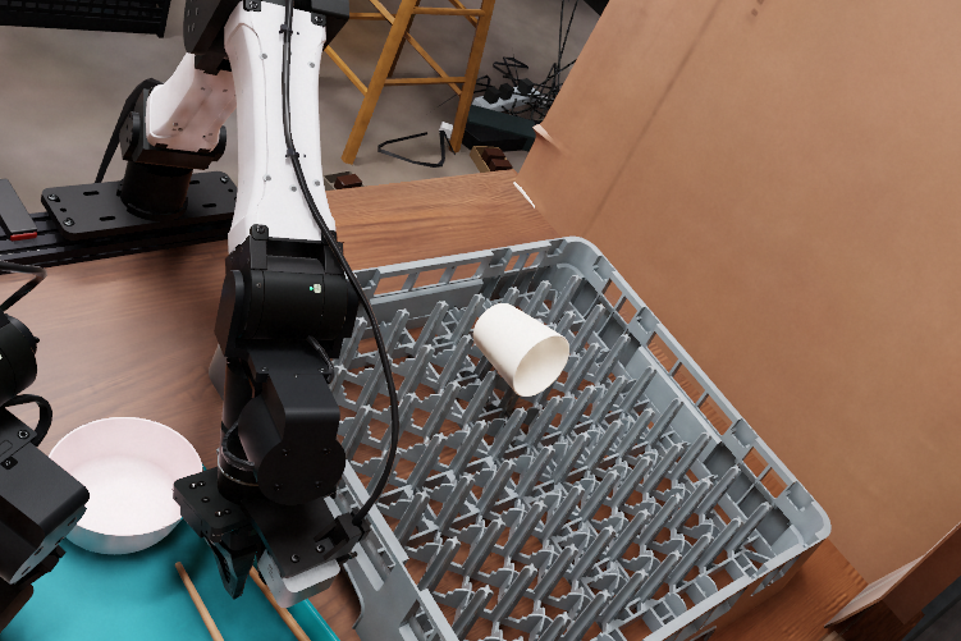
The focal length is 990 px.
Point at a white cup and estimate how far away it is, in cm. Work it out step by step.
Pixel: (502, 328)
Endpoints: (490, 307), (553, 381)
Size in pixels = √((553 − 490)² + (381 − 307)²) = 97 px
Actual size ≈ 10.5 cm
Depth = focal length × actual size / size in pixels = 990 × 10.5 / 97 = 107.2 cm
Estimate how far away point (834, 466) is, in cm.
122.3
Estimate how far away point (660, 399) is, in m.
1.240
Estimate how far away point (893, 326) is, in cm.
114.5
